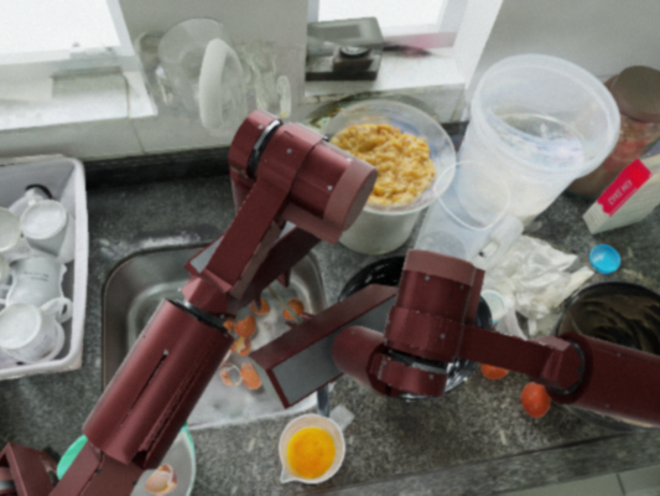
The distance from the camera to the spot at pixel 301,181 is 419 mm.
When the white mug at 21,330 and the spot at pixel 161,346 are compared by distance to the camera, the closer is the spot at pixel 161,346.
Measured from the camera, the spot at pixel 353,247 is 1089 mm away.
When the spot at pixel 265,315 and the spot at pixel 568,326 are compared by camera distance, the farther is the spot at pixel 265,315.
The distance between the lens and the spot at pixel 48,251 is 986 mm.
Between the spot at pixel 265,315 and the spot at pixel 353,247, the distance is 244 mm.
The spot at pixel 109,372 lies at roughly 1011 mm from the camera.
